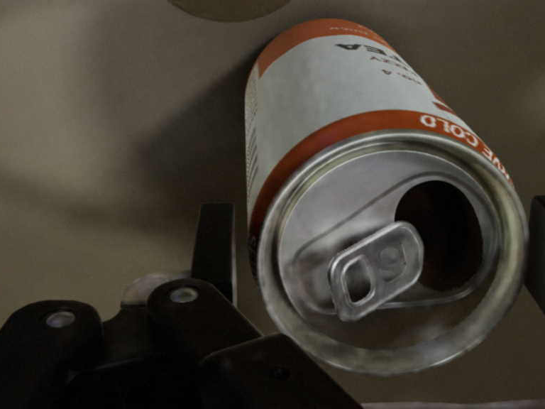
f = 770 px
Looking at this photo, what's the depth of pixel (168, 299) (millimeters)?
116 millimeters.
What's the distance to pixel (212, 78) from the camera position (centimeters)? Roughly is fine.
27 centimeters.
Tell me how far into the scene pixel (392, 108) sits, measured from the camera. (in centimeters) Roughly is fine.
15 centimeters.
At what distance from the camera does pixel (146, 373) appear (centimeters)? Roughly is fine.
11 centimeters.
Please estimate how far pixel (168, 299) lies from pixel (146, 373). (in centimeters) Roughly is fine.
1 centimeter.
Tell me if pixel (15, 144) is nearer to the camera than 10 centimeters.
No.
